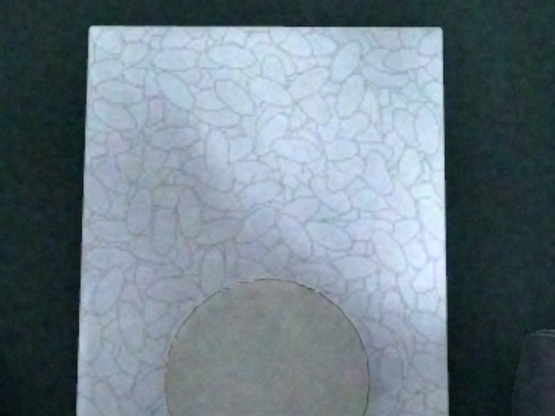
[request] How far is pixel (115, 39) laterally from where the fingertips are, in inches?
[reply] Left by 0.5in
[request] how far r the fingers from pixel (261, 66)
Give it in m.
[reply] About 0.033m
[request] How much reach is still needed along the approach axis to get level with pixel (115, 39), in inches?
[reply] About 0.4in
